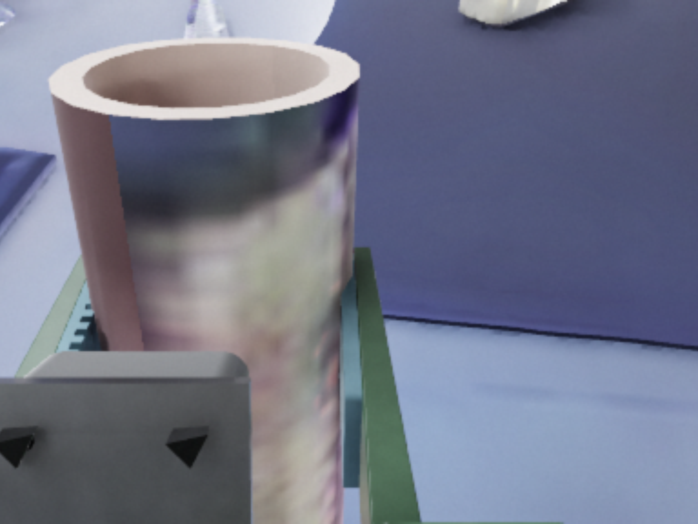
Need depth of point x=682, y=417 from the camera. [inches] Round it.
From the viewpoint of this photo, point x=682, y=417 is 13 in away.
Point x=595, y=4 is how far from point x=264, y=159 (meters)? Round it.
Taking depth into account, point x=264, y=159 and point x=595, y=4 are 0.62 m apart.
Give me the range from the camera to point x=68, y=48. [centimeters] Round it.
The distance between the lens and point x=68, y=48 is 65 cm.
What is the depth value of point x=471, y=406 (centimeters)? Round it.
Measured from the camera, point x=471, y=406 is 33 cm away.
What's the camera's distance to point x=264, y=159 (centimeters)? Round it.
Relative to the camera, point x=264, y=159 sits at a depth of 13 cm.
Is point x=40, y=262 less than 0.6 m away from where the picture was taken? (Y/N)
Y
